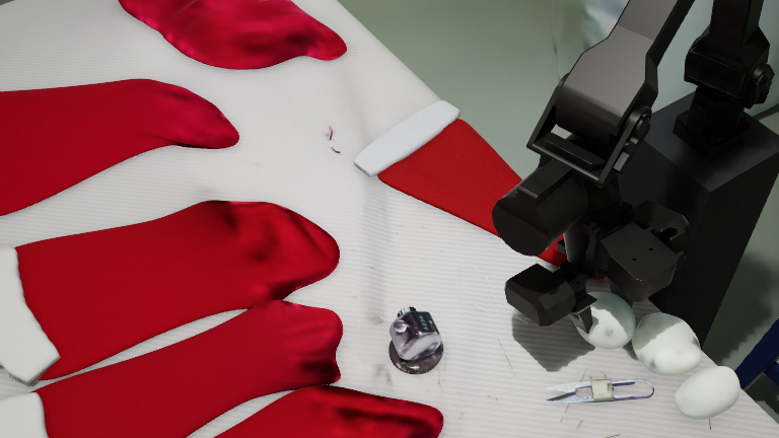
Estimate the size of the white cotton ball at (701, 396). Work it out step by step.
Real size ≈ 6.1 cm
Edge pixels: (679, 410), (737, 376)
Size in pixels = √((737 − 679)² + (410 − 376)²) = 67 px
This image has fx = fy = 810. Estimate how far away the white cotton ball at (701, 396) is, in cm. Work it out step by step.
Distance = focal length × real size / size in pixels = 810 × 6.1 / 67 = 73.7 cm
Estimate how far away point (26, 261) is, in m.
0.931
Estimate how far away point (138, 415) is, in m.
0.789
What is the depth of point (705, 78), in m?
0.903
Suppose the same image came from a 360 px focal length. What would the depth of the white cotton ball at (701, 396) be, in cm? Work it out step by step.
Distance = focal length × real size / size in pixels = 360 × 6.1 / 67 = 32.8 cm
